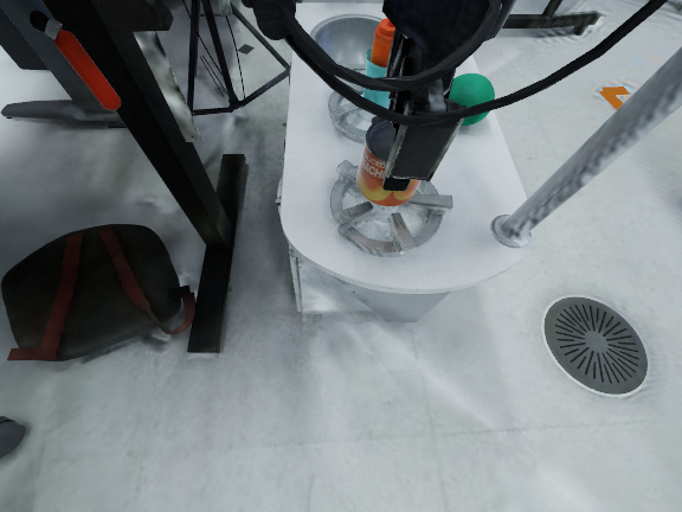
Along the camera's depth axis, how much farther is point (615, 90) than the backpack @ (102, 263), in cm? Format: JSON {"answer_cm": 59.1}
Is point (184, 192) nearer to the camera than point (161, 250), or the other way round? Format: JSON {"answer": "point (184, 192)"}
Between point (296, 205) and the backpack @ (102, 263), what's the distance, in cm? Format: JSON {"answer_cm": 62.5}
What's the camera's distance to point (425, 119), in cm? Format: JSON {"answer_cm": 16.9}
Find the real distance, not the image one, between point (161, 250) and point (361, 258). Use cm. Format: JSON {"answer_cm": 62.0}
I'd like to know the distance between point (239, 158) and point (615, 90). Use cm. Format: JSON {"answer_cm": 144.6}
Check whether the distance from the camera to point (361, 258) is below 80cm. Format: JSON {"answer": true}
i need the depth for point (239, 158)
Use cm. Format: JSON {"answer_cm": 92.6}
